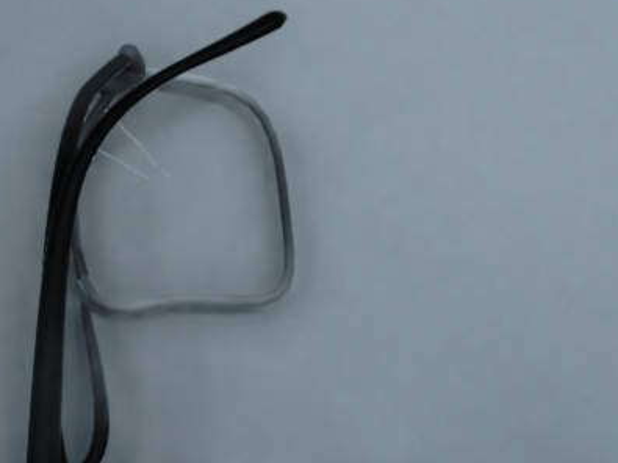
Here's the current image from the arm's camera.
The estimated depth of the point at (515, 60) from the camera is 7 inches.
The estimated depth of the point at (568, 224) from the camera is 6 inches.
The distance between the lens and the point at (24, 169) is 6 inches.
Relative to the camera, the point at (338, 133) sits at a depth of 7 inches.
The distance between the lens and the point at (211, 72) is 7 inches.
